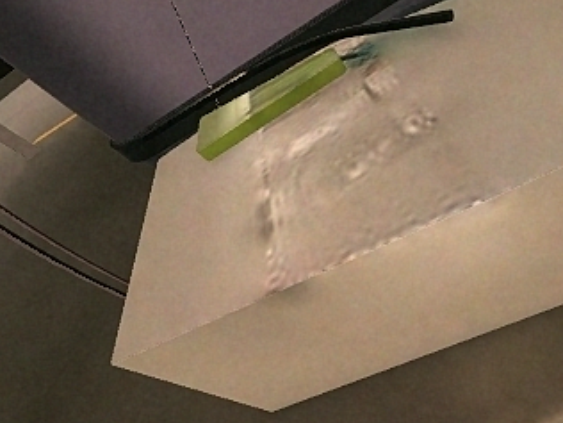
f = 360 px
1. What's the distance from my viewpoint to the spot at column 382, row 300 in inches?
8.2 inches.
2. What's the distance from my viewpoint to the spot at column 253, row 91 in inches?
12.8 inches.
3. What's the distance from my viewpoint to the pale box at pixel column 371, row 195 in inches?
7.5 inches.
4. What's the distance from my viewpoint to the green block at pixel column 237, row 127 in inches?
12.0 inches.
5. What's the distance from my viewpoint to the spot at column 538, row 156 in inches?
5.5 inches.
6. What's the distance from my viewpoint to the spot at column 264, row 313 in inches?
8.3 inches.
